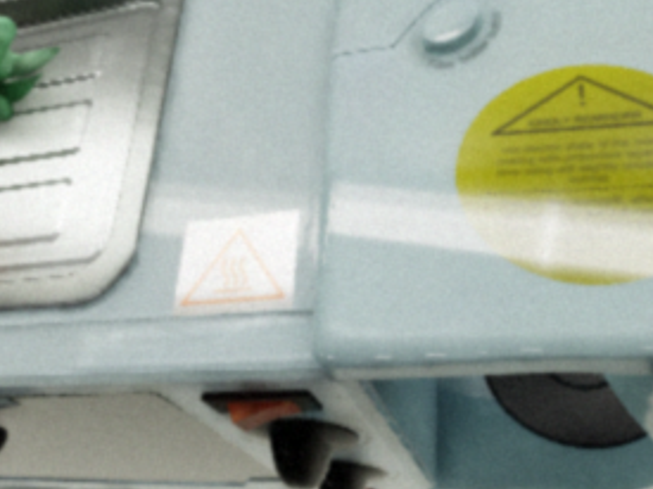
Question: Using depth, how far is the spot at pixel (x=428, y=22) from the spot at pixel (x=143, y=331)? Tell me briefly.
Answer: About 4.8 inches.

Question: How far away from the viewer does the light blue oven @ (x=423, y=195) sit? Tell me briefly.
Answer: Estimated at 7.5 inches.

Question: Give me the range from the camera to the spot at pixel (x=13, y=15). Answer in a sentence.
Answer: The camera is 11.6 inches from the spot at pixel (x=13, y=15).

Question: what is distance of the spot at pixel (x=428, y=22) to the camera
Tell me briefly.
Answer: 8.4 inches or so.

Question: Please tell me the depth of the spot at pixel (x=597, y=17) as seen from the camera. Answer in a sentence.
Answer: It's roughly 8.1 inches from the lens.

Question: Taking 3 inches as the threshold, is the spot at pixel (x=143, y=331) beyond it from the camera?
Answer: yes

Question: Can you tell how far the spot at pixel (x=537, y=124) is from the camera? Tell me briefly.
Answer: Around 7.6 inches.

Question: Estimate depth: the spot at pixel (x=146, y=259). Answer in a sentence.
Answer: The depth is 8.3 inches.

